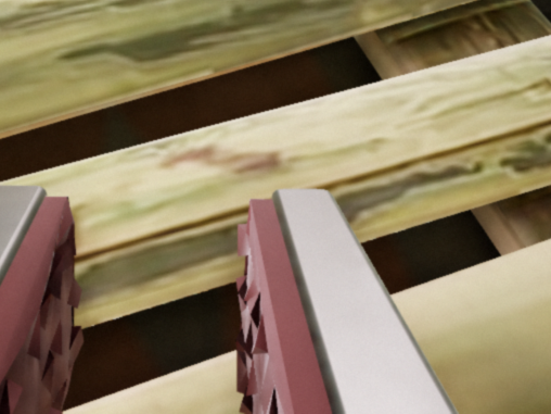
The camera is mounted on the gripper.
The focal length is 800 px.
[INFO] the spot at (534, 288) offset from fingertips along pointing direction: 1.6 centimetres
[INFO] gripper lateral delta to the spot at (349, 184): right by 2.3 centimetres
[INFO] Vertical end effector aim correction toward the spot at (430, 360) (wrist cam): down
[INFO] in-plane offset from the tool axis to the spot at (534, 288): right by 4.3 centimetres / down by 0.9 centimetres
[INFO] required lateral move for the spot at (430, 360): right
